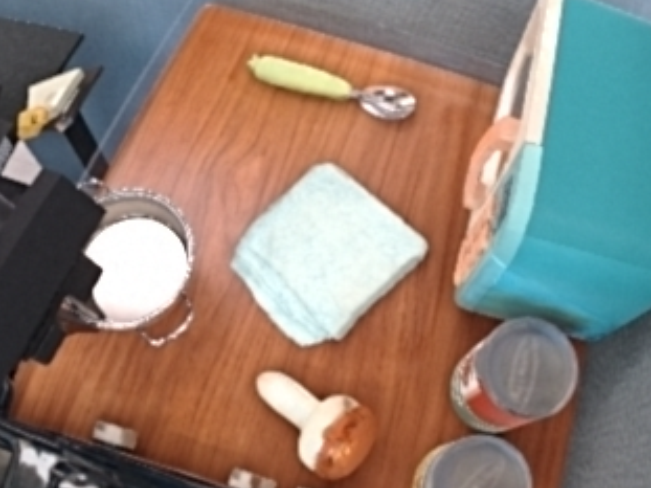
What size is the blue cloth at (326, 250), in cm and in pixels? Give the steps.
Real span ≈ 12.1 cm
Opposite edges: (266, 310), (378, 201)
Apparent span = √((378 - 266)² + (310 - 201)²) = 156 px
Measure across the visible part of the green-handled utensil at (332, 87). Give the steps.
Real span ≈ 14.8 cm
Opposite edges: (249, 66), (413, 108)
Apparent span = √((413 - 249)² + (108 - 66)²) = 169 px
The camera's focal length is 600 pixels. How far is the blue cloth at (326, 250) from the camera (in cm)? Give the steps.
Depth = focal length × real span / apparent span = 600 × 12.1 / 156 = 46.5 cm
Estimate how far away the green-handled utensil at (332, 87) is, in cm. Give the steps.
Depth = focal length × real span / apparent span = 600 × 14.8 / 169 = 52.5 cm
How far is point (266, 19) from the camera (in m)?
0.544
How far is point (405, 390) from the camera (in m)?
0.417
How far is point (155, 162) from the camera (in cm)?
47.3
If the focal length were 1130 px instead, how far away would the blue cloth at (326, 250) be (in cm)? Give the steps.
Depth = focal length × real span / apparent span = 1130 × 12.1 / 156 = 87.6 cm
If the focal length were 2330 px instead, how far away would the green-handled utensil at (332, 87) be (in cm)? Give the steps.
Depth = focal length × real span / apparent span = 2330 × 14.8 / 169 = 204.0 cm
